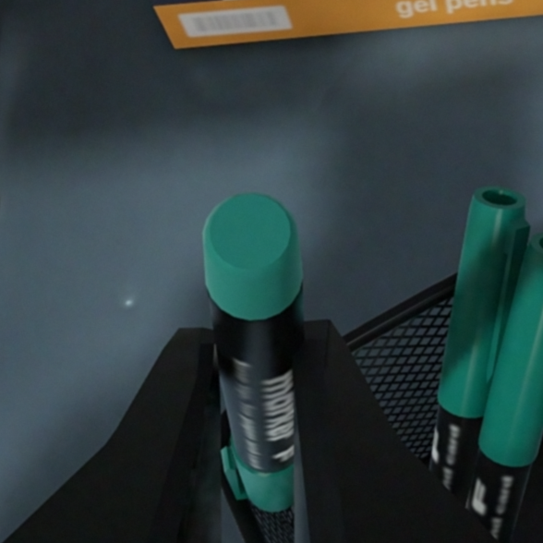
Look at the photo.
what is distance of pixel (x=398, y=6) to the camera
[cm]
Roughly 38.1 centimeters from the viewpoint.
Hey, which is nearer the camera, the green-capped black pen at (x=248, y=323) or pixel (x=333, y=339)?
The green-capped black pen at (x=248, y=323) is in front.
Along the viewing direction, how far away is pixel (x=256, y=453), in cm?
Depth: 16.5 centimeters.
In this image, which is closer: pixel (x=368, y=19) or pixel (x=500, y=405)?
The closer one is pixel (x=500, y=405).
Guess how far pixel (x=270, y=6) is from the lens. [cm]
It's 38.9 centimeters away.
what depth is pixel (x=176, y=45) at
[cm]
The camera is 41.5 centimeters from pixel (x=176, y=45).
